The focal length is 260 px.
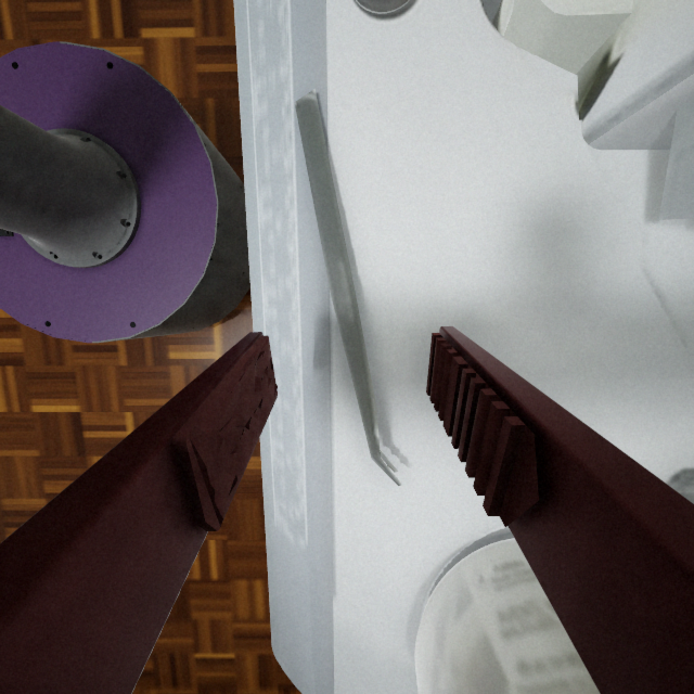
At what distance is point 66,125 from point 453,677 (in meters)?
0.88

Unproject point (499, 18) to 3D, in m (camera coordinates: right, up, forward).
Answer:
(0.056, 0.120, 0.096)

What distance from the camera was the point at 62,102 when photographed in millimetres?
499

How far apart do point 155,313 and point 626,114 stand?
2.194 feet

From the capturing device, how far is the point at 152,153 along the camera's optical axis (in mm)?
508

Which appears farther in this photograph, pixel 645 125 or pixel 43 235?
pixel 43 235

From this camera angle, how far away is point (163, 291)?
0.54 m

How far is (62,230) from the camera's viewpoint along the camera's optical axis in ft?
1.49

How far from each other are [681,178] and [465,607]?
157 mm

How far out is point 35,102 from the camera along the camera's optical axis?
1.637 feet

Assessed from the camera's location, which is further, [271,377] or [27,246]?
[27,246]

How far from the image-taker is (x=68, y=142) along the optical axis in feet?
1.49

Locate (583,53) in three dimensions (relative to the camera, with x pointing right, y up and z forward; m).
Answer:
(0.081, 0.101, 0.090)

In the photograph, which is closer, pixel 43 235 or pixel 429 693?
pixel 429 693

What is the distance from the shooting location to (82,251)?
1.658 ft

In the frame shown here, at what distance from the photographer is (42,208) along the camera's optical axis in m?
0.41

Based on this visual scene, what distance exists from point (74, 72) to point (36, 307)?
45.5 cm

